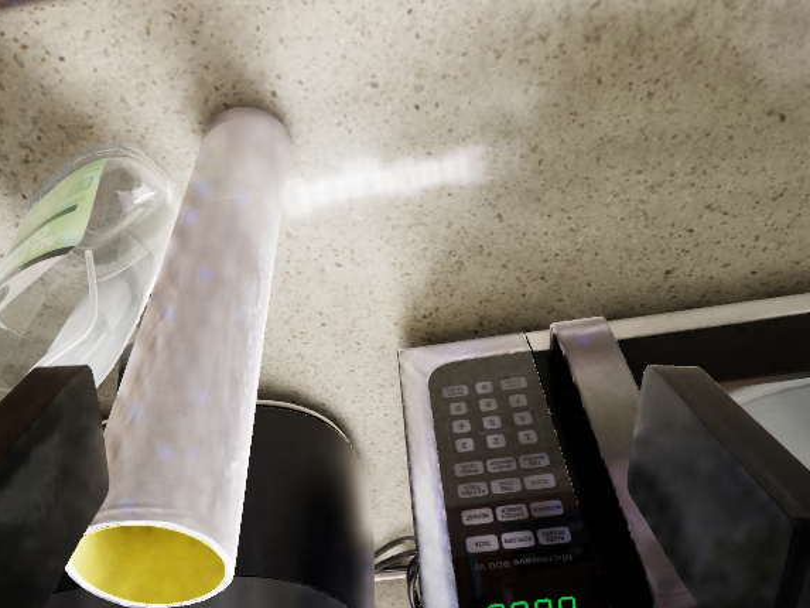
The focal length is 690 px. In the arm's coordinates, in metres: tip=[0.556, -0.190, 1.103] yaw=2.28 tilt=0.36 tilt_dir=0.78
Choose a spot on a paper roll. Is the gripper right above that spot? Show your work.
Paper roll: pixel (166, 485)
Spot straight below the gripper: above the image
Gap right in the image ≈ -0.054 m
Gap up in the image ≈ -0.080 m
Image right, in the arm's axes = (cos(yaw), sin(yaw)) = (cos(2.28), sin(2.28)) = (-0.651, 0.759)
Image up, in the arm's axes = (-sin(yaw), cos(yaw)) = (-0.759, -0.651)
Move = gap right × image right + gap up × image up = -0.054 × (-0.651, 0.759) + (-0.080) × (-0.759, -0.651) = (0.096, 0.011) m
Target = tip + move = (0.556, -0.190) + (0.096, 0.011) = (0.652, -0.179) m
Length of the move = √(0.096² + 0.011²) = 0.097 m
Lined up (within 0.02 m)? 0.097 ≥ 0.02, so no
